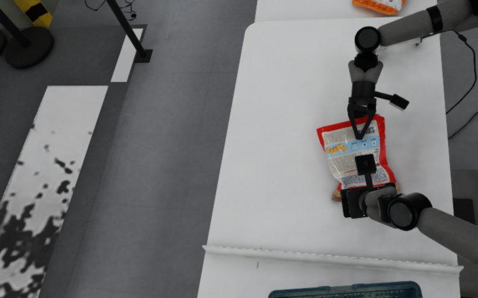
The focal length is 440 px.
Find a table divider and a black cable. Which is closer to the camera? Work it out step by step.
Table divider: at (284, 255), depth ~ 104.8 cm
Black cable: at (460, 35), depth ~ 128.4 cm
Compare the depths: 104.8 < 128.4
Closer to the camera: table divider
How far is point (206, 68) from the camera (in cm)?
237.6
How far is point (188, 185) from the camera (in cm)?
205.8
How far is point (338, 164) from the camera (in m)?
1.087
